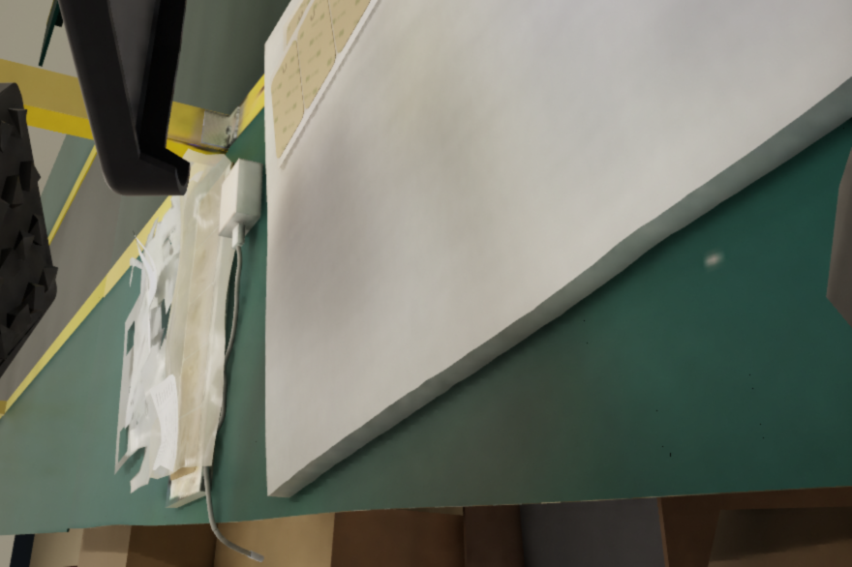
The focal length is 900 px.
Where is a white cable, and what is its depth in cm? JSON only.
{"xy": [236, 316], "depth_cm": 73.9}
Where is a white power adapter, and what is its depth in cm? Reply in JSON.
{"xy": [245, 196], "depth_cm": 74.5}
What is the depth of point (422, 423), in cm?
43.5
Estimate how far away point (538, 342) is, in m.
0.36
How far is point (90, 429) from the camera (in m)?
1.29
